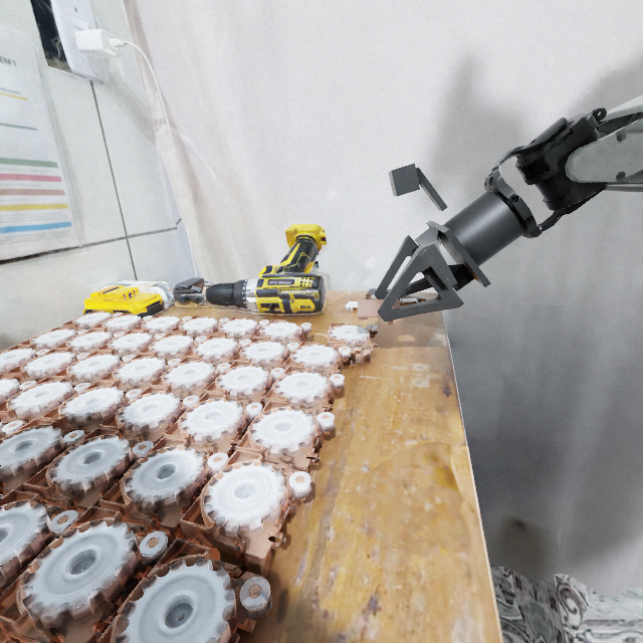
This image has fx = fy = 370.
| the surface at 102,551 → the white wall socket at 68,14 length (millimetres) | 781 |
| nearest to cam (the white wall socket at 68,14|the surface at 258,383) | surface at 258,383 |
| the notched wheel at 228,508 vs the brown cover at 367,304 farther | brown cover |
